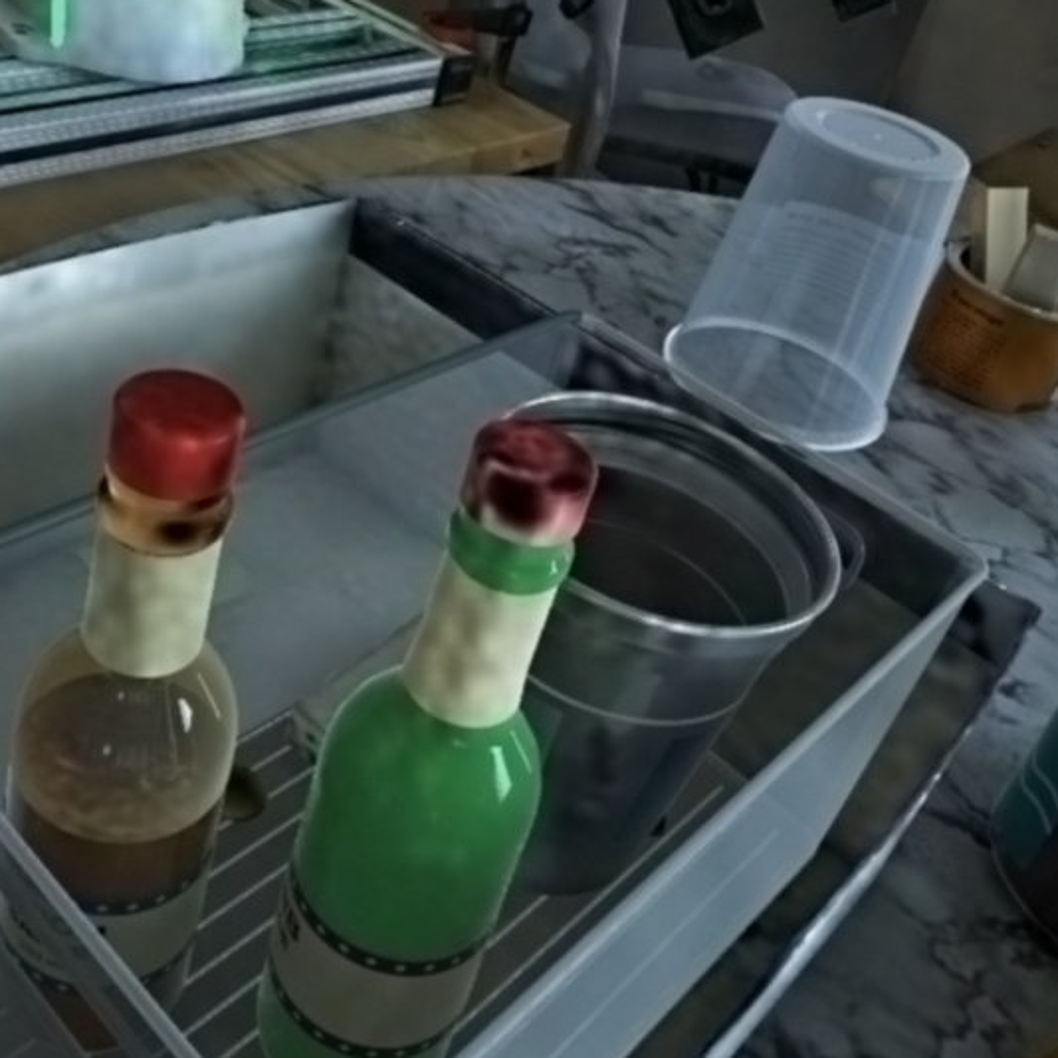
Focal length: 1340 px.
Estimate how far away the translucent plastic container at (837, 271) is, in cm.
60.9
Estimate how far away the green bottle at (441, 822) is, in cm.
28.4
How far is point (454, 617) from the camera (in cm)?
26.4
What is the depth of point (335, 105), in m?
0.92
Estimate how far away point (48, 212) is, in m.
0.74
